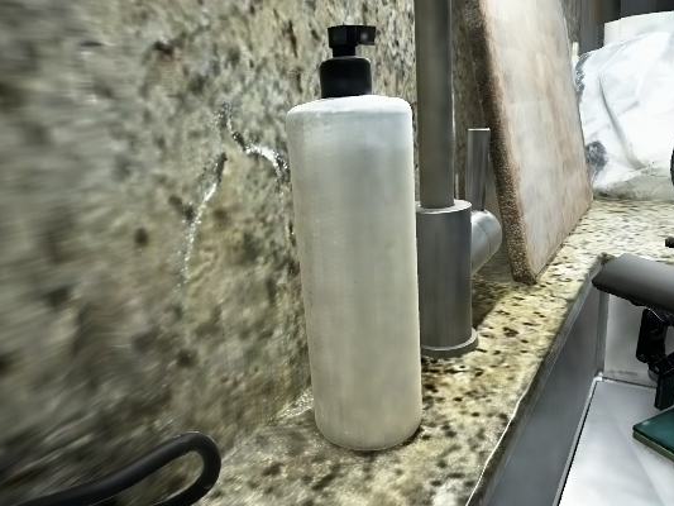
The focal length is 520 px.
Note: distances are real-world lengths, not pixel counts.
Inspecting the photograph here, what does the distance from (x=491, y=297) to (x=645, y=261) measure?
12.9 centimetres

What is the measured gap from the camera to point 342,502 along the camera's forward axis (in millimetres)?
238

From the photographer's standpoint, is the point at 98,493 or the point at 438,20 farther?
the point at 438,20

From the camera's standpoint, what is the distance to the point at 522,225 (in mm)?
465

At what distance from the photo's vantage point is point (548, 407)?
1.171 ft

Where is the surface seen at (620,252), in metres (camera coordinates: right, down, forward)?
(0.308, -0.001, 0.556)

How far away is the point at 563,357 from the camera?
0.393 metres

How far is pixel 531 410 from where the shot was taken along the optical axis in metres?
0.313

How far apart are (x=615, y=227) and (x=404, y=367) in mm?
518

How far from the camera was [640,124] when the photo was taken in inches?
29.09

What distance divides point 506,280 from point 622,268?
0.337 feet

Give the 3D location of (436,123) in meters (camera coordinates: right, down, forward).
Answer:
(0.065, -0.084, 0.333)

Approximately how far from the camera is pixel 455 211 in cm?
33.8

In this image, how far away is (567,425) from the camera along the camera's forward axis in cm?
44.1

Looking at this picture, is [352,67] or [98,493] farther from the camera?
[352,67]

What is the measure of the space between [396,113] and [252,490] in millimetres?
190

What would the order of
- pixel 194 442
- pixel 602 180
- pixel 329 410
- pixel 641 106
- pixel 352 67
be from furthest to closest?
pixel 602 180, pixel 641 106, pixel 329 410, pixel 352 67, pixel 194 442
